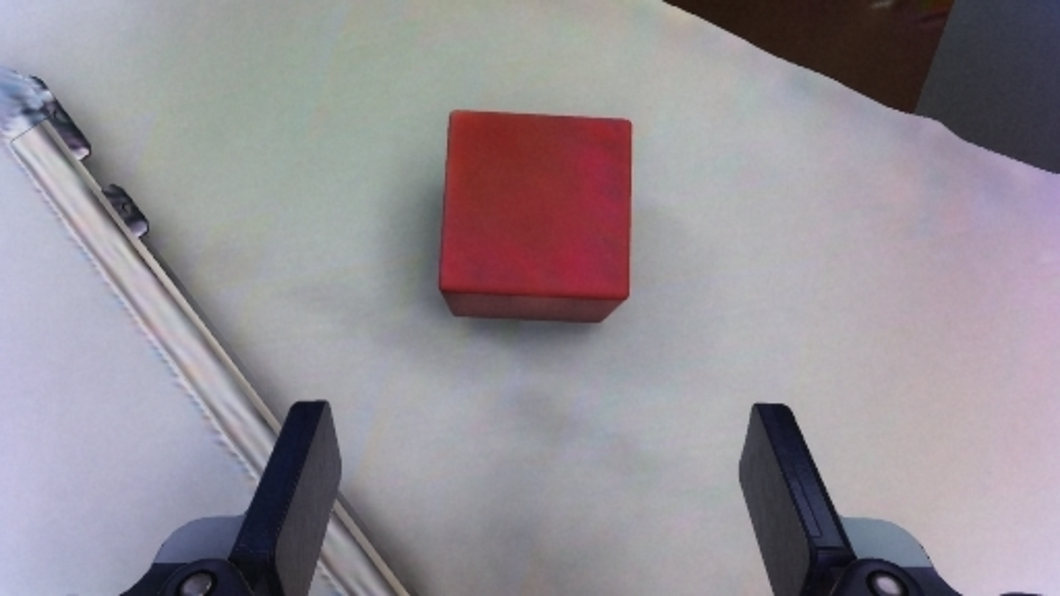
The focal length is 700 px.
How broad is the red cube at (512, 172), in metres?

0.050

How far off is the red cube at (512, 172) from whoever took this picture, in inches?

7.3

